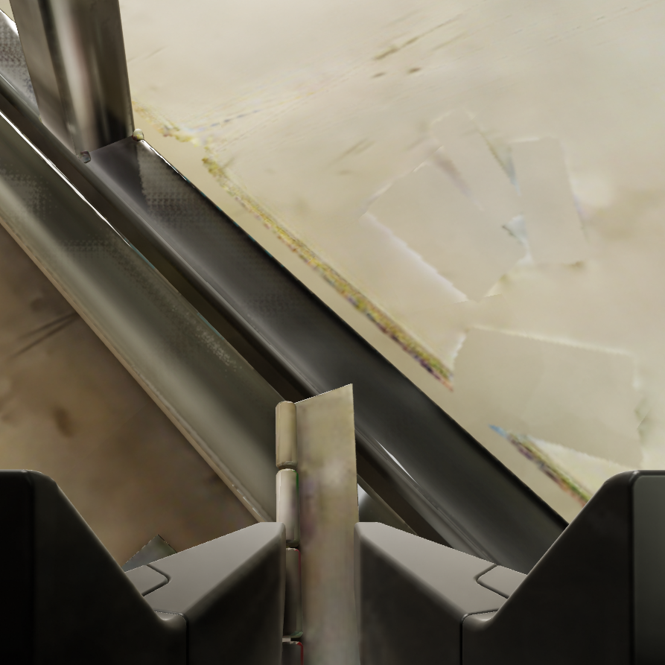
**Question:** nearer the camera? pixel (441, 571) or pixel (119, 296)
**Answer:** Pixel (441, 571) is closer.

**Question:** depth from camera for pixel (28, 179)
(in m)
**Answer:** That's 0.179 metres.

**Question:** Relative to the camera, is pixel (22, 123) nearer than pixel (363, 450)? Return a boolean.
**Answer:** False

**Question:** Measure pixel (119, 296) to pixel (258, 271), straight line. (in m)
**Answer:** Best guess: 0.040 metres.

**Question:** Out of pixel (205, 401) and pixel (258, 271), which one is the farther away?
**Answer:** The farther one is pixel (258, 271).

